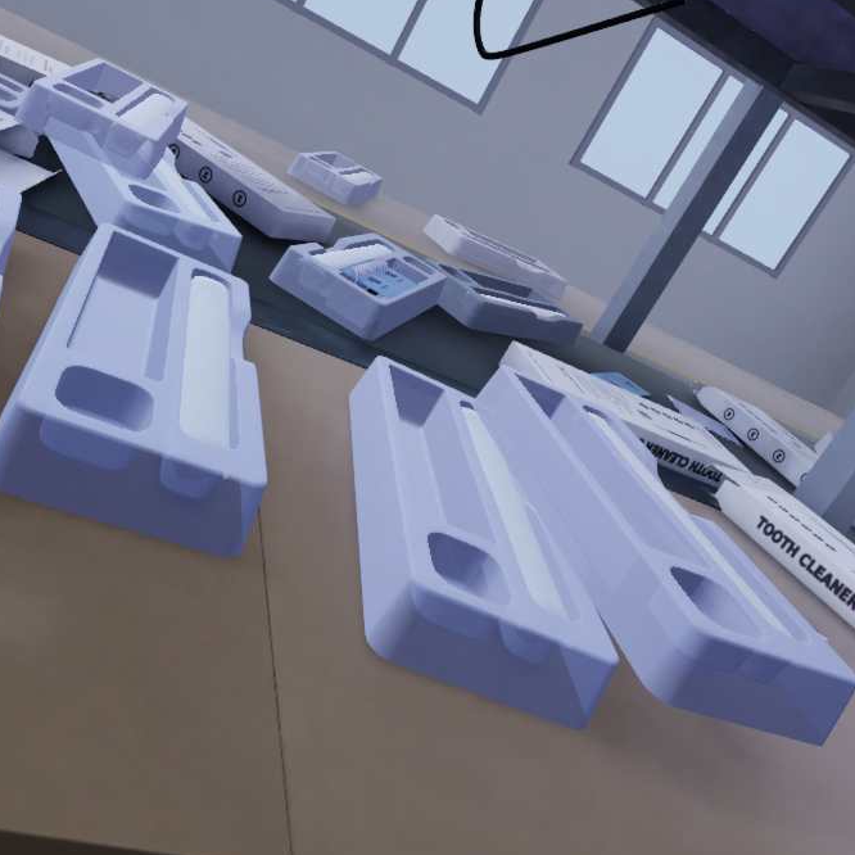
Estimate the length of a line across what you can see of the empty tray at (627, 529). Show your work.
Actual span ≈ 23.8 cm
Edges: (482, 389), (808, 743)
Apparent span = sqrt((808 - 482)^2 + (743 - 389)^2) = 481 px
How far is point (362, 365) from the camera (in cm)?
58.9
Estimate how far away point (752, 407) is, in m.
1.125
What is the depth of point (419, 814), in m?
0.251
